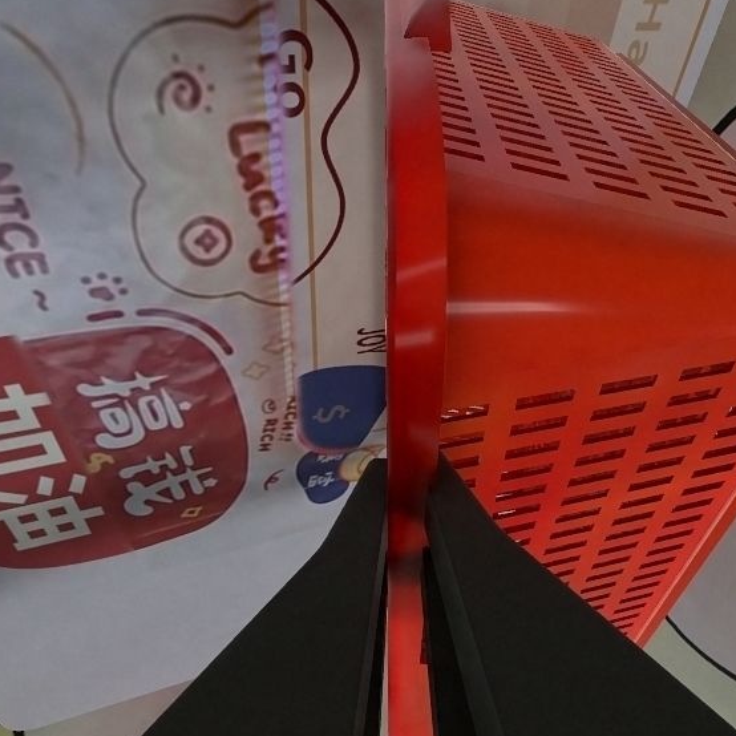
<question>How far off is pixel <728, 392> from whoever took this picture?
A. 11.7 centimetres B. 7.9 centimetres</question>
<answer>A</answer>
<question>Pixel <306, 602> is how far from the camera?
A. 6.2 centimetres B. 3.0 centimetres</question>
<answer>A</answer>
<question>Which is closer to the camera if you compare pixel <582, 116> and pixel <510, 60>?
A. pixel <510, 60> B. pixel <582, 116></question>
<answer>B</answer>
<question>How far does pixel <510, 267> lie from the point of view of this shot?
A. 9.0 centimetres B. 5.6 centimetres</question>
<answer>A</answer>
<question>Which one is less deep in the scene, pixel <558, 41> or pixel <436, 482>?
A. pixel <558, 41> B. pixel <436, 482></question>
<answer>B</answer>
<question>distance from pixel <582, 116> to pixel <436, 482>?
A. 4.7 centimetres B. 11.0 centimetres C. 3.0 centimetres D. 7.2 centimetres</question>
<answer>B</answer>
